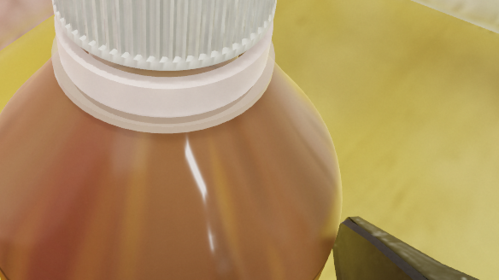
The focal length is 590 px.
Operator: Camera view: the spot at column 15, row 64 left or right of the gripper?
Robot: Left.
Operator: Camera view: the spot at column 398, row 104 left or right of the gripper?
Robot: Right.
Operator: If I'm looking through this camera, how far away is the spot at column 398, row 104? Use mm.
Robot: 318 millimeters.
